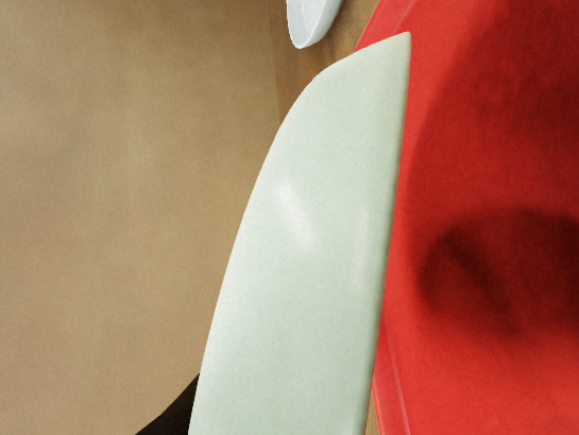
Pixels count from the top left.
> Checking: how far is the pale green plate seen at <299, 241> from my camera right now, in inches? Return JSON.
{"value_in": 1.4}
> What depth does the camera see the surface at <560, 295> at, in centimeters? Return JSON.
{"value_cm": 12.0}
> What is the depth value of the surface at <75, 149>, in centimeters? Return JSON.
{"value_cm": 47.6}
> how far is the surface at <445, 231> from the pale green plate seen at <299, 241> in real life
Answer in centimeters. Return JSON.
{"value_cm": 16.4}
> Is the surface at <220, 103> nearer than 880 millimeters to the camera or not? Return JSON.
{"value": true}
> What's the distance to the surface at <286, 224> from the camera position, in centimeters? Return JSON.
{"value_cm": 3.8}
